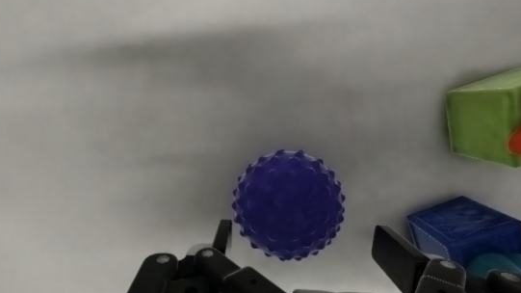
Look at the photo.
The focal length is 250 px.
Query: Can you estimate how wide the purple spiky ball actually is in centimetres? Answer in JSON.
Result: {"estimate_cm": 7.7}
